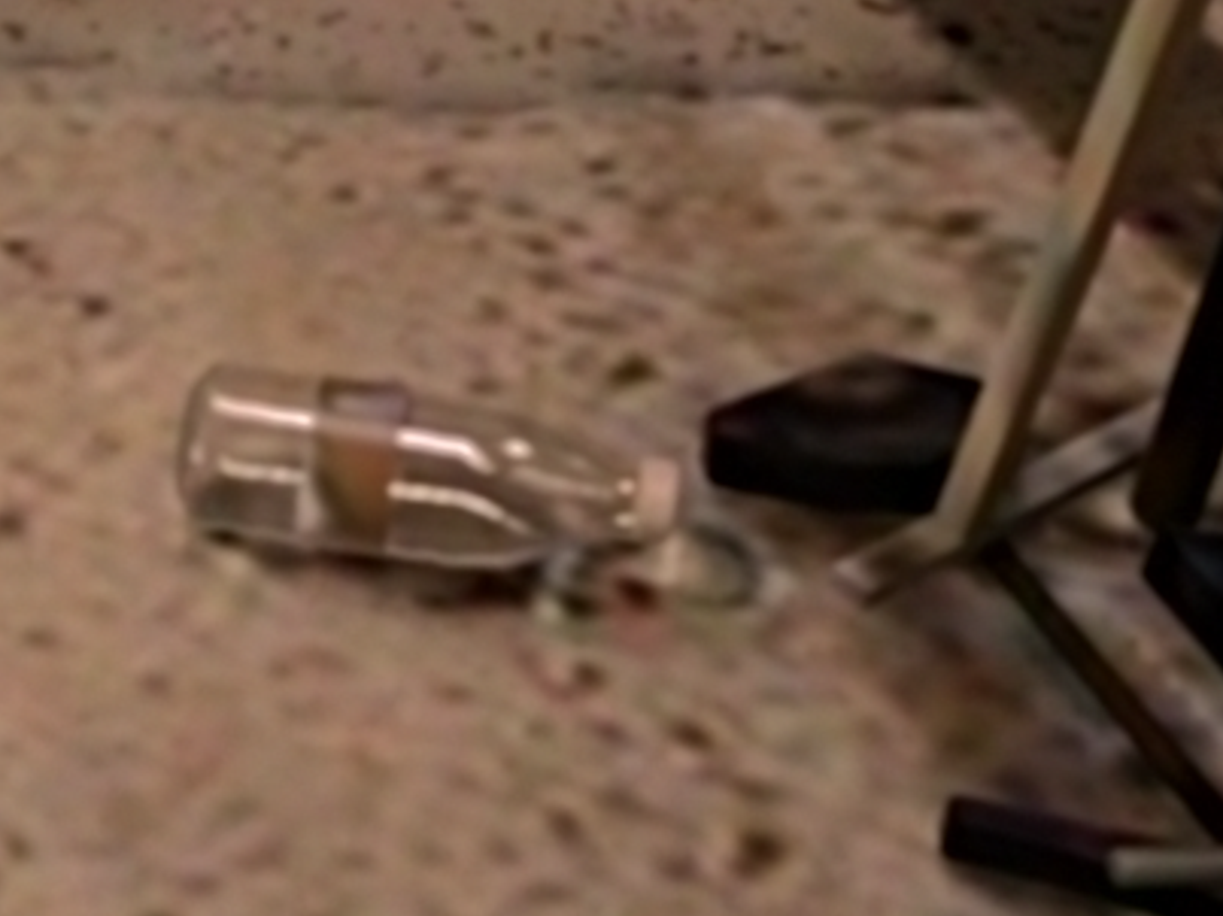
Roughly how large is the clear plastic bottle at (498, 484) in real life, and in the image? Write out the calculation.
Real size ~ 16.7 cm
Edge pixels: (176, 438), (673, 509)
Size in pixels = sqrt((673 - 176)**2 + (509 - 438)**2) = 502 px
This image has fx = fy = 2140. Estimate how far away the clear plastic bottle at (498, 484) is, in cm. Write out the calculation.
Distance = focal length * real size / size in pixels = 2140 * 16.7 / 502 = 71.2 cm
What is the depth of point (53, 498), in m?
0.755
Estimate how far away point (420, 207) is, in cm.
86.6
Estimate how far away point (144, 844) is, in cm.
66.0
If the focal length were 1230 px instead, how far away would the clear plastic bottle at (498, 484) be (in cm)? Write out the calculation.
Distance = focal length * real size / size in pixels = 1230 * 16.7 / 502 = 40.9 cm
